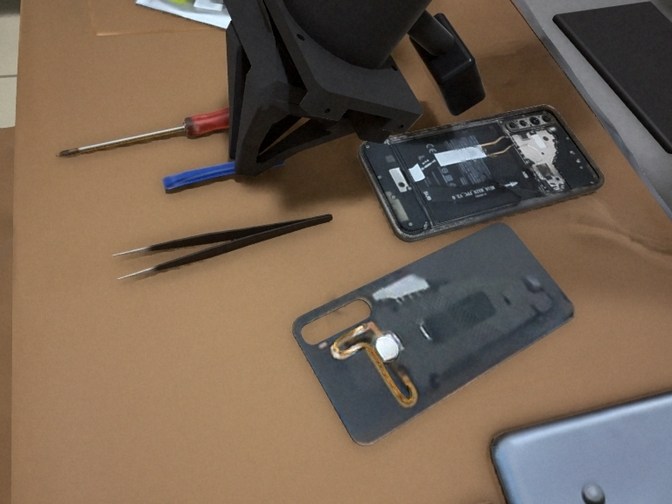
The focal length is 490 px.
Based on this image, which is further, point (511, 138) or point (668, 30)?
point (668, 30)

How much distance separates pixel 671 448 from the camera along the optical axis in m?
0.248

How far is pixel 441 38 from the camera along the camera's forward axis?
0.256 m

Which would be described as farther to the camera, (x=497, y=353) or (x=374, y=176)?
(x=374, y=176)

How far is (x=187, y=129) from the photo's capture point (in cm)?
30.0

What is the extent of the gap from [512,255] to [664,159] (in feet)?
0.893

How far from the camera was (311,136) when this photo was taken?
0.878 ft

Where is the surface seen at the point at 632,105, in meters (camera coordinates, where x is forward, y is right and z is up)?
(0.485, 0.290, 0.144)

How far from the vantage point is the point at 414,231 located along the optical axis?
293 mm

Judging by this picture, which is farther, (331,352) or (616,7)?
(616,7)

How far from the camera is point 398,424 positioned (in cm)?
23.9

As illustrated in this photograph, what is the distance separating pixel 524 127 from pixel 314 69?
0.210m

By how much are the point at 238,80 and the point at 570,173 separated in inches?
8.95

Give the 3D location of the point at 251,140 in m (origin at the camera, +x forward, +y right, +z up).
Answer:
(0.254, -0.043, 0.057)

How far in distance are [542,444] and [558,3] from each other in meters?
0.519

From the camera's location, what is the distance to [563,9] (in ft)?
1.828

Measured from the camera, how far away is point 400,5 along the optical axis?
0.649 feet
